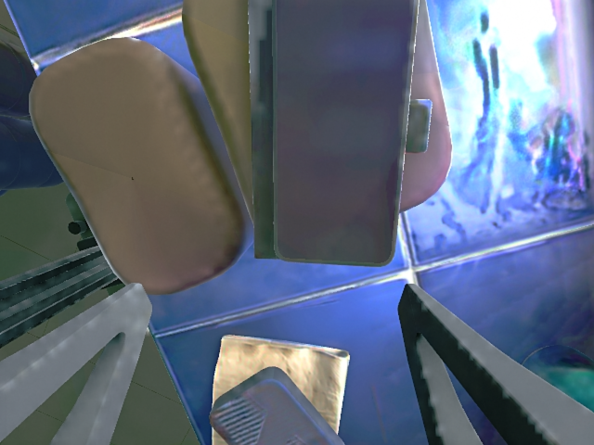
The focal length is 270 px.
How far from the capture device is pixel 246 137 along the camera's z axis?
0.545 feet

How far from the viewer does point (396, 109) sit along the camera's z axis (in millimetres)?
140

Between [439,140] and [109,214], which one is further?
[109,214]

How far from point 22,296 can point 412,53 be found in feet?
2.387

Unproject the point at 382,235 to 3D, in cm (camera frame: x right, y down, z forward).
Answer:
(5.0, 0.8, 15.5)

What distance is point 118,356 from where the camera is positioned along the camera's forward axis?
7.9 cm

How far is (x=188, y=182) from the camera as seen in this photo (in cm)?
18.5

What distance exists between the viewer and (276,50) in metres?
0.141

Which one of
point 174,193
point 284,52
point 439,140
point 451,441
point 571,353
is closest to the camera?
point 451,441

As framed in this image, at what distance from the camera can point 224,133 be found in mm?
171

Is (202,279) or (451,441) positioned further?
(202,279)

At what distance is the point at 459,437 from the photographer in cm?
6.9

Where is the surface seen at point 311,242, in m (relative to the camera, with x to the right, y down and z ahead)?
(0.009, 0.012, 0.161)

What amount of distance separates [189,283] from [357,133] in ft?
0.522

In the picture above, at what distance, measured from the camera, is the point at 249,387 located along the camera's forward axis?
28.4cm

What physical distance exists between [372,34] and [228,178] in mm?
133

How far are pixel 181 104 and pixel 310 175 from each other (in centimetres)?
10.5
